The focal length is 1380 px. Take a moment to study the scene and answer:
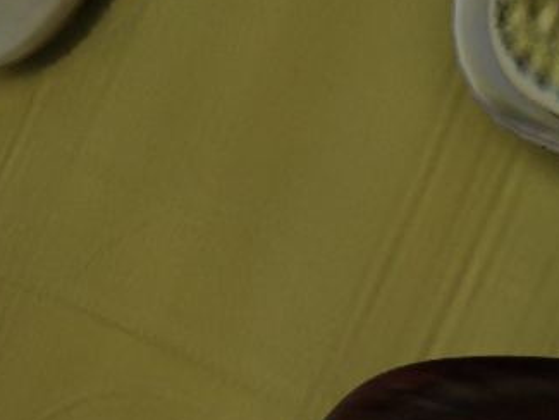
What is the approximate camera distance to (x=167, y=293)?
33.3cm

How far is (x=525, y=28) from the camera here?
0.892ft

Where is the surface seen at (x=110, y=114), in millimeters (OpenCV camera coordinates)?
(-44, -25, 366)

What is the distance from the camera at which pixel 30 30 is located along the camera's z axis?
1.210ft

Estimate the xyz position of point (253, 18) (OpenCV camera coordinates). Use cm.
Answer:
(-0.6, -4.8, 34.5)

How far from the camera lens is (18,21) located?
365mm

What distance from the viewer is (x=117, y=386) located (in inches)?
13.10

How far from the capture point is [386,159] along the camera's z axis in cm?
30.5

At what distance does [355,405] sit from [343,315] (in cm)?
23.6

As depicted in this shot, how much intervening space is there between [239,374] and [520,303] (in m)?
0.071

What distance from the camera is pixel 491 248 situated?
0.280 meters

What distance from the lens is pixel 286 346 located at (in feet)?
1.000

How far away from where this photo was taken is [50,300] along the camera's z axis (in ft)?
1.173

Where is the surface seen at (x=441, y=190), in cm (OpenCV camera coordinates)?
(3.4, -0.4, 29.3)
